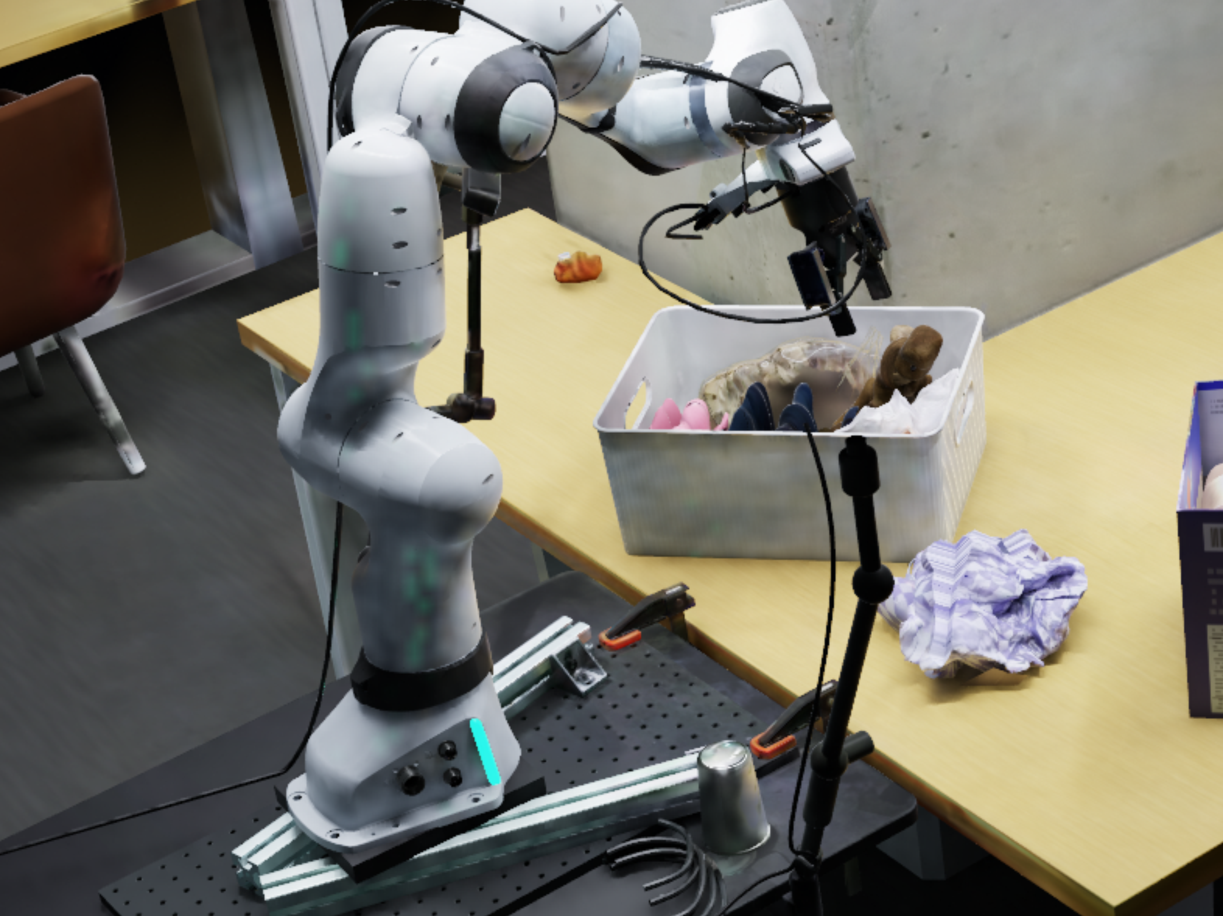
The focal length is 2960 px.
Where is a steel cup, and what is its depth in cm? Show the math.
Pixel: (728, 828)
Endpoints: (729, 740), (737, 855)
Apparent span = sqrt((737 - 729)**2 + (855 - 740)**2) = 115 px
Actual span ~ 10.6 cm
Distance = focal length * actual span / apparent span = 2960 * 10.6 / 115 = 272.8 cm
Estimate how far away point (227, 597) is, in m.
4.733
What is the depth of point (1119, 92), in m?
3.570
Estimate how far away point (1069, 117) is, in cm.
353.6
